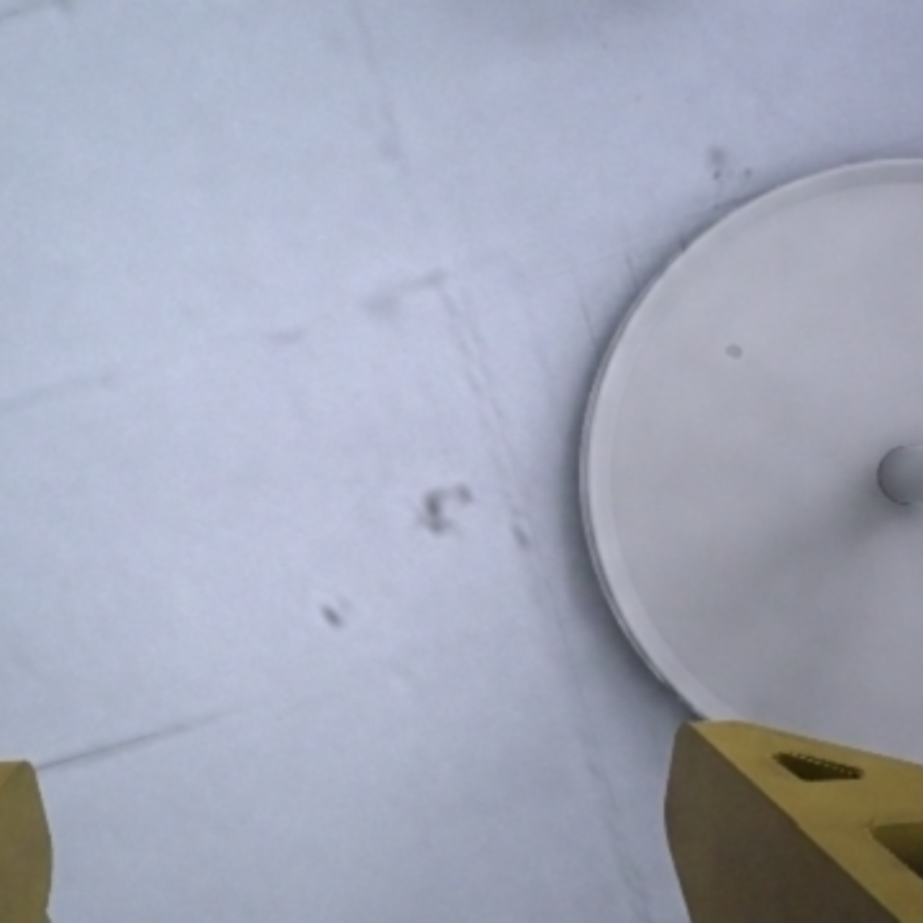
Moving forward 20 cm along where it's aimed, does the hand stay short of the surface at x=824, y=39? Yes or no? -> yes
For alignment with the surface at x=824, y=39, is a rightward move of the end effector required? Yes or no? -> yes
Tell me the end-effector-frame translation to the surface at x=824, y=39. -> 17.9 cm to the right, 2.8 cm up, 31.0 cm forward
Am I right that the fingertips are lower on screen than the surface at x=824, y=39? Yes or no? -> yes
